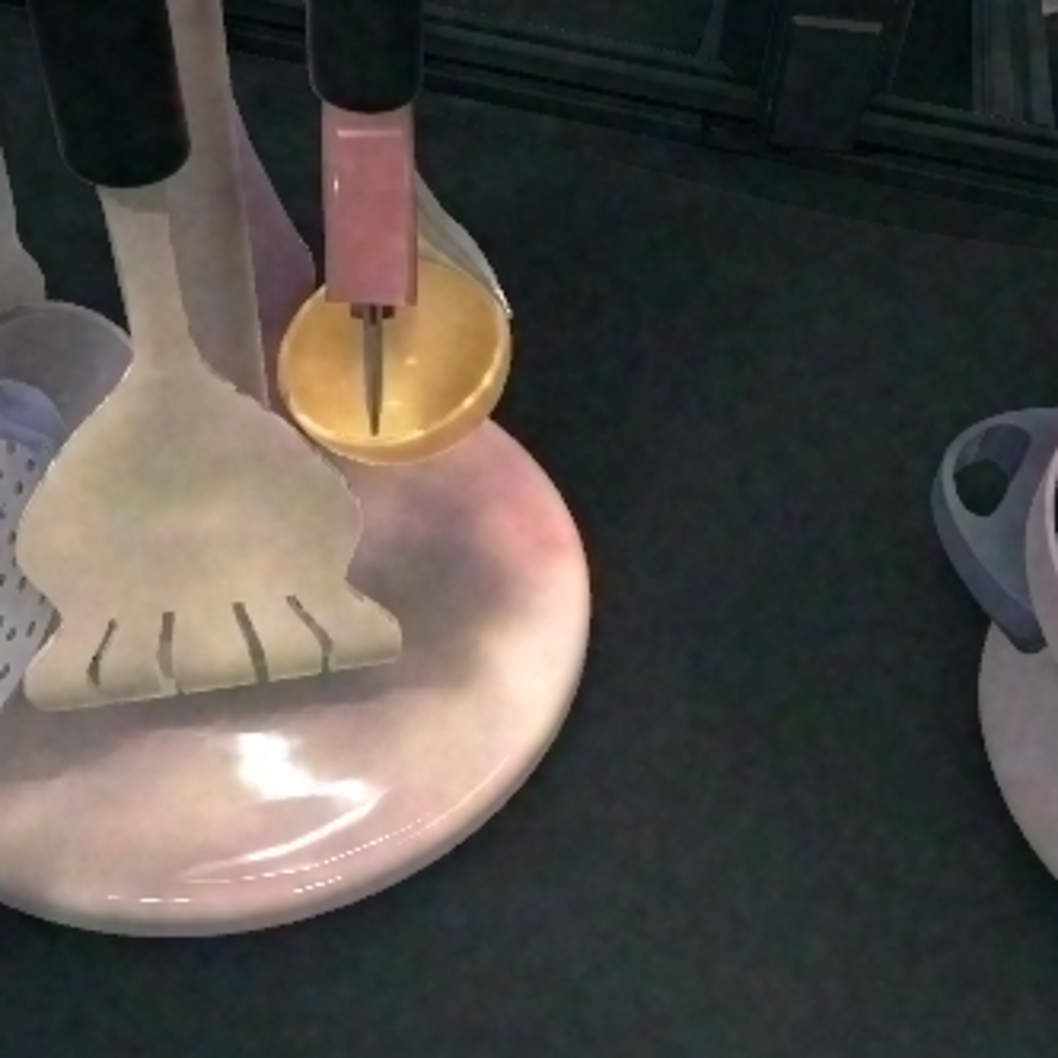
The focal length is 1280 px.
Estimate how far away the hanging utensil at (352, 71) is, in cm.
14.6
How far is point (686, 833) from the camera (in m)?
0.231
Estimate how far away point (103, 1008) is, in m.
0.198
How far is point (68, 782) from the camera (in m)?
0.213
